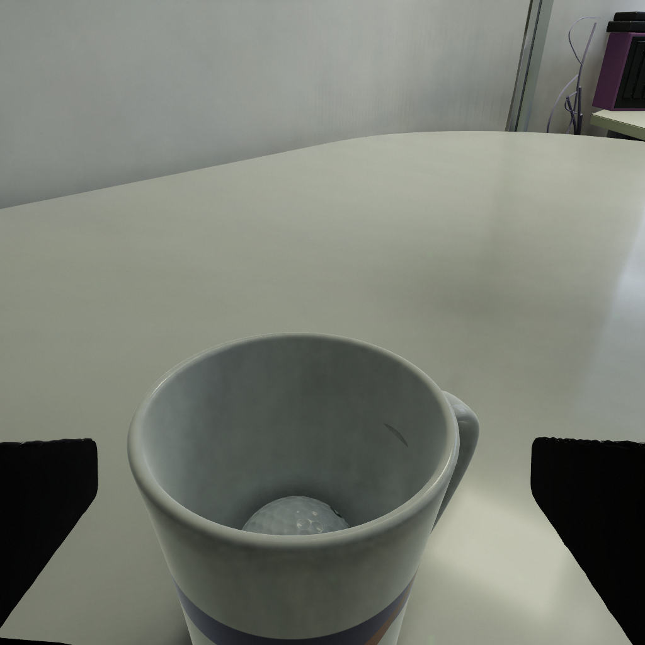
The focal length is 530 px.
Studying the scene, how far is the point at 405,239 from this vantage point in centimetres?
54.7

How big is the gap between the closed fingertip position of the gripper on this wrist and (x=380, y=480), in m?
0.08

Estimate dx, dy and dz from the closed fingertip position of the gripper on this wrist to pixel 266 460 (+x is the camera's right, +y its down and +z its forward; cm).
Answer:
(-1.8, 1.9, 8.0)

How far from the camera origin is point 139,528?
0.22m

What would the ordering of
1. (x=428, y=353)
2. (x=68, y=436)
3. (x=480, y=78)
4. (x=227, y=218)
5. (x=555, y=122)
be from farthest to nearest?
(x=555, y=122)
(x=480, y=78)
(x=227, y=218)
(x=428, y=353)
(x=68, y=436)

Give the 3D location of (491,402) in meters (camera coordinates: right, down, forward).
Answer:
(0.098, 0.046, 0.306)

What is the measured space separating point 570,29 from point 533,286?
3.663 ft

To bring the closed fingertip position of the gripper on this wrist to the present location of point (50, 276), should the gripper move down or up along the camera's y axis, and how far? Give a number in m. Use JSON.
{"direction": "up", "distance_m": 0.068}

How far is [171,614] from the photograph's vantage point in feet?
0.63

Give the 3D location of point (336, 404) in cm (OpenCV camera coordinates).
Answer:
(0.5, 2.8, 17.9)

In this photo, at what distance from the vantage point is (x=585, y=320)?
0.40m

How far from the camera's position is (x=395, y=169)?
2.717 feet

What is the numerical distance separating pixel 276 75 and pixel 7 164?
1.488 ft

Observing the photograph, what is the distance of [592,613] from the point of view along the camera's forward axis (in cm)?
19.5

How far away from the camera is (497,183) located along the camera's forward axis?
0.76 metres

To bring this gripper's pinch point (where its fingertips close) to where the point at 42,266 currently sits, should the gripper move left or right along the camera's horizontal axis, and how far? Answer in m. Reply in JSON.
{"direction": "left", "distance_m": 0.243}

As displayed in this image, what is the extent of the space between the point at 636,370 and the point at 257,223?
389 mm

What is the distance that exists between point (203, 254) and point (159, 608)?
0.35 m

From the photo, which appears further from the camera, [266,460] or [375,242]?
[375,242]

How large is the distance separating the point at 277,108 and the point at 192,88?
0.18 metres

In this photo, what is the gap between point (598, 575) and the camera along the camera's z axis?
0.08 m

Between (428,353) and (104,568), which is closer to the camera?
(104,568)

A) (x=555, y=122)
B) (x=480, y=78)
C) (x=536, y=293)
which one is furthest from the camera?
(x=555, y=122)

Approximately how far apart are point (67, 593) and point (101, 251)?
36.3 cm

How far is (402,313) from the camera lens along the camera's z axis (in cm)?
40.2

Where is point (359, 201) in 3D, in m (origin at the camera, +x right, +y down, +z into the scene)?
(0.046, -0.152, 0.666)

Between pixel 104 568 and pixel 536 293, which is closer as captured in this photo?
pixel 104 568
